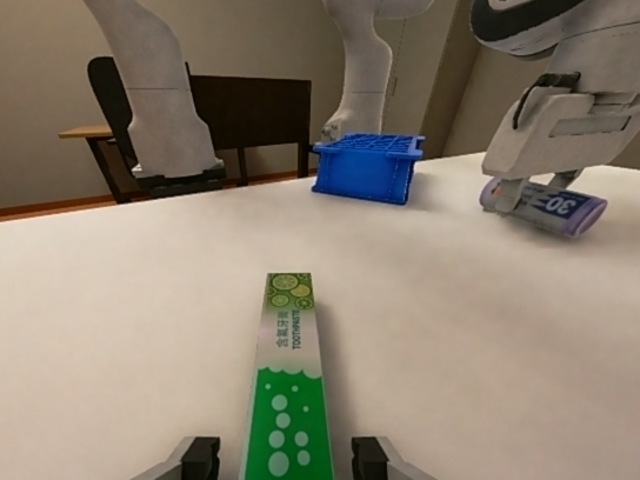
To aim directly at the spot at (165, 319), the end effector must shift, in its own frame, up.
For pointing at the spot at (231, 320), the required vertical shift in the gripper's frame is up.
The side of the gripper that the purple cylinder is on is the right.
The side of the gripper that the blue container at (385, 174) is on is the right.
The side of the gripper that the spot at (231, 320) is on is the left.
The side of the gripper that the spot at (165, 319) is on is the left.
